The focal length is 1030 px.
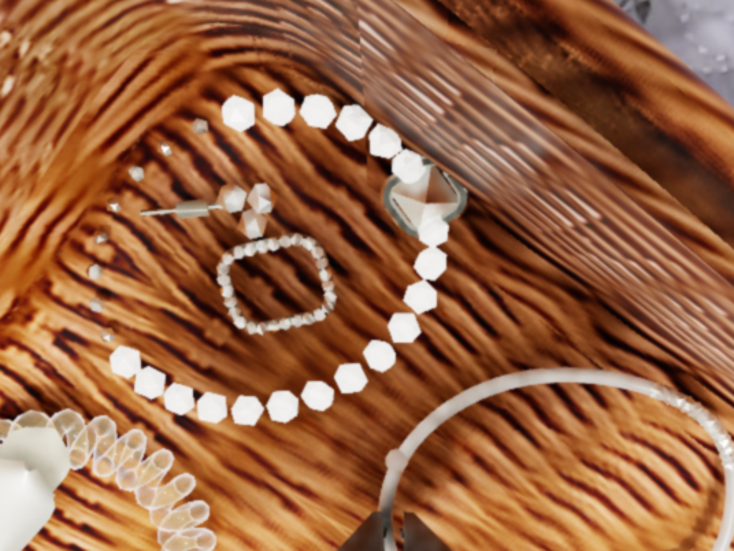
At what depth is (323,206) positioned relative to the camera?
0.170 meters

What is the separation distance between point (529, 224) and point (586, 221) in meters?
0.024

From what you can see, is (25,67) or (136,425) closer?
(25,67)

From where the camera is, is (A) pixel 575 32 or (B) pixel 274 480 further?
(B) pixel 274 480

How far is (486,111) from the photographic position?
126mm

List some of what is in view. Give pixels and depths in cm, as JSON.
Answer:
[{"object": "square sparkly earring", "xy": [274, 246], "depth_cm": 16.8}, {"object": "white bead bracelet", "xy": [406, 188], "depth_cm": 16.5}]

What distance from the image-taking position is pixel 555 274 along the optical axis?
0.173 meters

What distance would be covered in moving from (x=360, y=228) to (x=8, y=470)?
0.221 feet

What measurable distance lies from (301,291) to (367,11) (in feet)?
0.212

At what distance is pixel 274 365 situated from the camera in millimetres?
181

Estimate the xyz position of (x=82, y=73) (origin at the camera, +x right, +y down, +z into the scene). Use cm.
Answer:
(-4.0, -2.8, 14.5)

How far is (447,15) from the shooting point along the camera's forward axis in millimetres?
108

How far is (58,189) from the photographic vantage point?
164mm

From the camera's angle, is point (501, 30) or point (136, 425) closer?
point (501, 30)

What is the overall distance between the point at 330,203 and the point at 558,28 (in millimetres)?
70

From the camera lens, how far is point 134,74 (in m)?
0.157

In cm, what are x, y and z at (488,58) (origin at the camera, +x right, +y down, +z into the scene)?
(1.3, -2.3, 11.0)

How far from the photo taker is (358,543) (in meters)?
0.158
